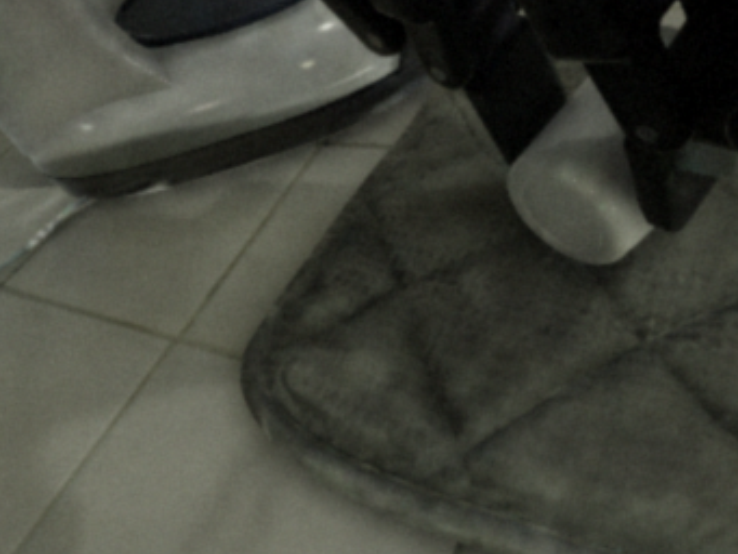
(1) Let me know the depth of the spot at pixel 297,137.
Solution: roughly 9.6in
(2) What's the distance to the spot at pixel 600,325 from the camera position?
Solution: roughly 5.6in
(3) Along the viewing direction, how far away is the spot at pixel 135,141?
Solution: roughly 9.3in
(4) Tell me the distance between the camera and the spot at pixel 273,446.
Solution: roughly 6.0in
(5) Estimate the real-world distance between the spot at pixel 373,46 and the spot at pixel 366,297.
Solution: roughly 2.8in
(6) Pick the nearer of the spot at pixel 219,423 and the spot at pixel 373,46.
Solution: the spot at pixel 373,46
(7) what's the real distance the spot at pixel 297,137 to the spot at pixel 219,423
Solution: roughly 5.3in
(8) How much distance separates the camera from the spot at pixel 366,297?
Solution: roughly 6.7in
